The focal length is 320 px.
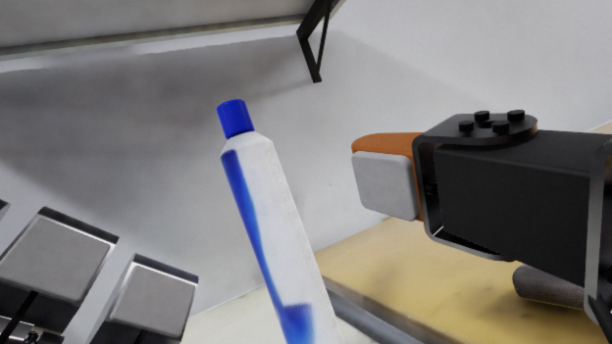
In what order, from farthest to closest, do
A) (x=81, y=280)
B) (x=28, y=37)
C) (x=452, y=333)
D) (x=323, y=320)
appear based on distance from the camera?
(x=28, y=37) > (x=452, y=333) > (x=323, y=320) > (x=81, y=280)

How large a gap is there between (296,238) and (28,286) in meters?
0.111

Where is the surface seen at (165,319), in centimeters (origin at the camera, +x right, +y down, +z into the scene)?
(-5.3, 5.6, 12.0)

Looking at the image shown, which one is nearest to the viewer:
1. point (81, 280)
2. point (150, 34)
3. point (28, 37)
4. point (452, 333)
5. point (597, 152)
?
point (597, 152)

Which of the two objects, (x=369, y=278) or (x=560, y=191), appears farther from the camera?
(x=369, y=278)

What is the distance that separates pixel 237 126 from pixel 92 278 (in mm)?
98

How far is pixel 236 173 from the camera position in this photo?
0.171 m

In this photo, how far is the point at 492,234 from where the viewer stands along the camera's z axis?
0.271ft

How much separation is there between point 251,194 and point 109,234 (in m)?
0.067

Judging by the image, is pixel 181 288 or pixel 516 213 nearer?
pixel 516 213

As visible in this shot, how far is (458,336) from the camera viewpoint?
0.681 feet

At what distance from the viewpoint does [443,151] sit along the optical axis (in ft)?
0.283

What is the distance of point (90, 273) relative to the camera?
113 millimetres

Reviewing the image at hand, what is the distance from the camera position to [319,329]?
17.0cm

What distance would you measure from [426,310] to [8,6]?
0.537 meters

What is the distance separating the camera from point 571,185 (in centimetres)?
6.2

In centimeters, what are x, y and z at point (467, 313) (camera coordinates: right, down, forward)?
(11.7, 10.2, 23.0)

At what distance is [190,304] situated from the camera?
0.430ft

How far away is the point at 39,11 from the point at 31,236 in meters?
0.413

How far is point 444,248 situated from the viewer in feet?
1.221

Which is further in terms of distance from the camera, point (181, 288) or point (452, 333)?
point (452, 333)

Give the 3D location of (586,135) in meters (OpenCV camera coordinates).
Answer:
(0.063, -0.008, 0.071)

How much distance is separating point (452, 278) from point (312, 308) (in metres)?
0.179
